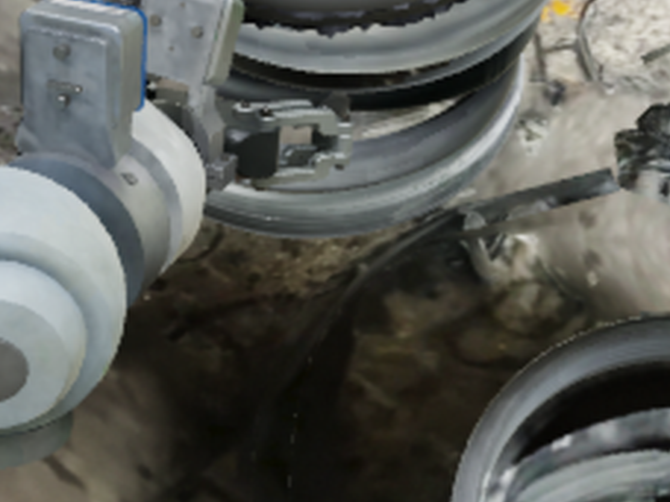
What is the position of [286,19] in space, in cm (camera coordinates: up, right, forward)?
(11.4, -2.3, 66.1)

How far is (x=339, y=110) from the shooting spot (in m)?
0.69

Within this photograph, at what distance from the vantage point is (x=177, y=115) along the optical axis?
618mm

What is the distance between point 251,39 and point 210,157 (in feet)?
0.32

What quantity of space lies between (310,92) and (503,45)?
0.11m

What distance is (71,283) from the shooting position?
46.7 centimetres

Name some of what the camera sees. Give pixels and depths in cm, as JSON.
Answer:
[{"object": "dark grey ring", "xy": [371, 4], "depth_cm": 65.2}, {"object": "round black container", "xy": [580, 362], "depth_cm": 70.0}]

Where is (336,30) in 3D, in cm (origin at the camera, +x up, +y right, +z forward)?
(10.8, 0.1, 66.3)

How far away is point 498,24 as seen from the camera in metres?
0.69

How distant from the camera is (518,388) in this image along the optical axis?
682 mm

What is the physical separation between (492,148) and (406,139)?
75mm

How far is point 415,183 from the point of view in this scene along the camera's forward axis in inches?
30.50

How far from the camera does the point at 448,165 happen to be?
78.2cm

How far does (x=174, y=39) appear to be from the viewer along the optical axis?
607mm
